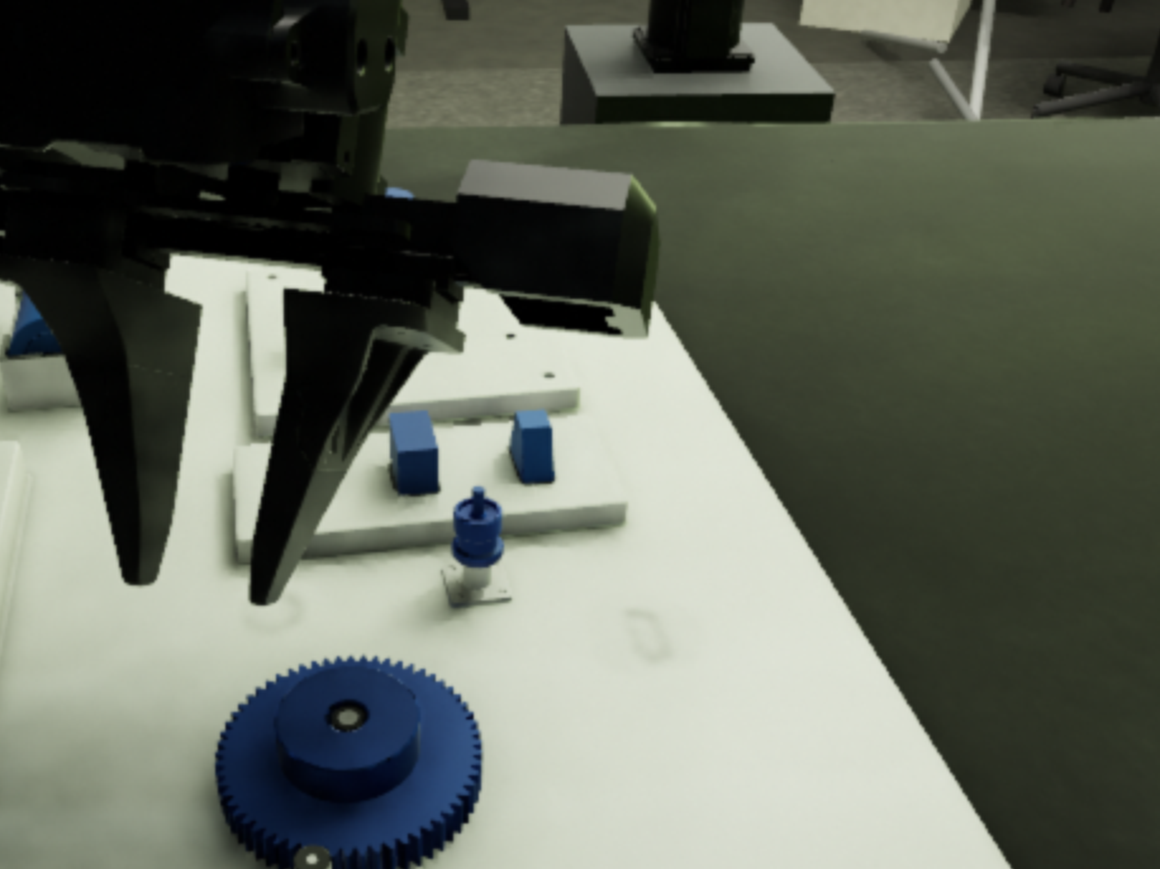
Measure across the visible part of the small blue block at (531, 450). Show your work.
Real span ≈ 2.2 cm
Opposite edges: (528, 410), (534, 483)
Span in the image = √((534 - 528)² + (483 - 410)²) = 73 px
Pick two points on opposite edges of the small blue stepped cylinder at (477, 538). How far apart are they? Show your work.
Real span ≈ 2.3 cm
Opposite edges: (477, 487), (477, 567)
Span in the image = 567 - 487 = 80 px
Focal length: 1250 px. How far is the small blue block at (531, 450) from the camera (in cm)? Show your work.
Depth = focal length × real span / span in the image = 1250 × 2.2 / 73 = 37.7 cm
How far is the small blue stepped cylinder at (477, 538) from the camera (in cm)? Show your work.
Depth = focal length × real span / span in the image = 1250 × 2.3 / 80 = 35.9 cm
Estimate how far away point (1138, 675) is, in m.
0.339
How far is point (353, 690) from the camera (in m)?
0.294
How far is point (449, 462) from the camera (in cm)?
39.0
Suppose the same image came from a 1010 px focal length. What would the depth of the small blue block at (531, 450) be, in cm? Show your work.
Depth = focal length × real span / span in the image = 1010 × 2.2 / 73 = 30.4 cm
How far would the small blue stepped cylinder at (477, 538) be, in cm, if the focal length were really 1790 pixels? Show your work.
Depth = focal length × real span / span in the image = 1790 × 2.3 / 80 = 51.5 cm
